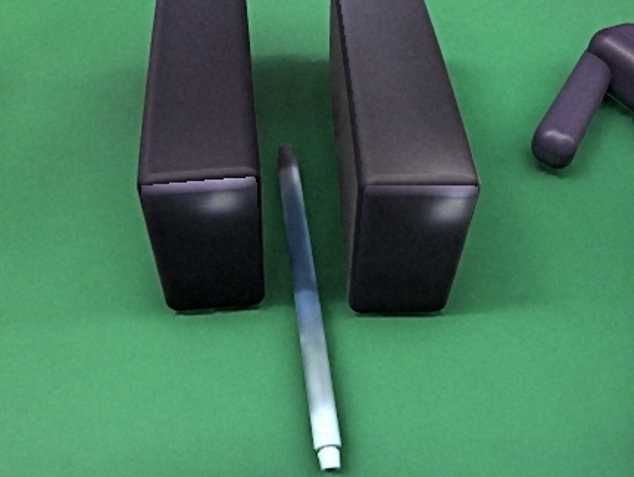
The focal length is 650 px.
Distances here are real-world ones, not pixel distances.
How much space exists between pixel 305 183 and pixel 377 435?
0.347ft

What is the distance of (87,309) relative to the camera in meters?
0.217

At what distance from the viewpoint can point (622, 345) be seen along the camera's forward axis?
8.45 inches

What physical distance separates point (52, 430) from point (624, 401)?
0.623ft

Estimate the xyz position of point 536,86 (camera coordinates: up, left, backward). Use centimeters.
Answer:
(7.7, -10.6, -30.5)

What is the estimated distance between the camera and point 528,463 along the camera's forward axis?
18.7cm

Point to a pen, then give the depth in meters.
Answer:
(315, 377), 0.194 meters

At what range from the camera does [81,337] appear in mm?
210

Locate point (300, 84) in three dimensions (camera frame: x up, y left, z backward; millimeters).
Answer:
(71, 7, -295)

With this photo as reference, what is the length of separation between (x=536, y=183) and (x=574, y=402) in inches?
3.88

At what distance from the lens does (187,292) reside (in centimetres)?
20.6

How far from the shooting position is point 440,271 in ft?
0.653

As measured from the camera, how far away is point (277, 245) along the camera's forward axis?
236mm

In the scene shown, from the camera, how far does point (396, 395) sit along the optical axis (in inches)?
7.89
